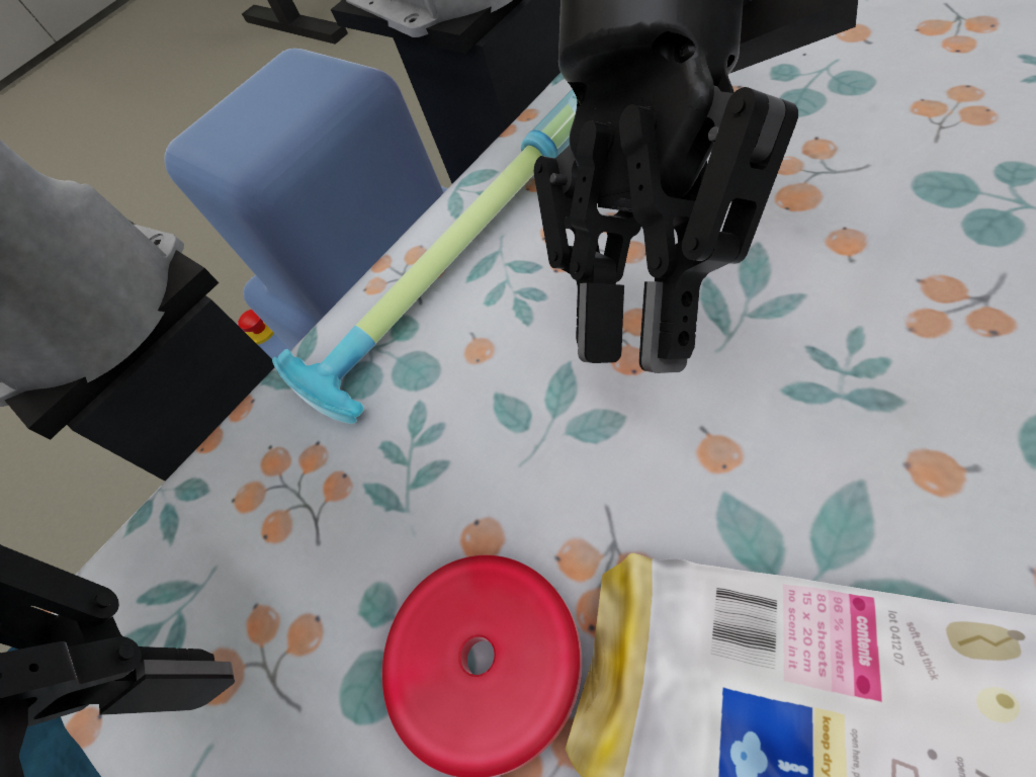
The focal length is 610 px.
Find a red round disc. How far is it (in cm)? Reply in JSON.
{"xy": [534, 692], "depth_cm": 27.4}
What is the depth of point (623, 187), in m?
0.26
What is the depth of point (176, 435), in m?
0.52
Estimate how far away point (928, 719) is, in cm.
22.0
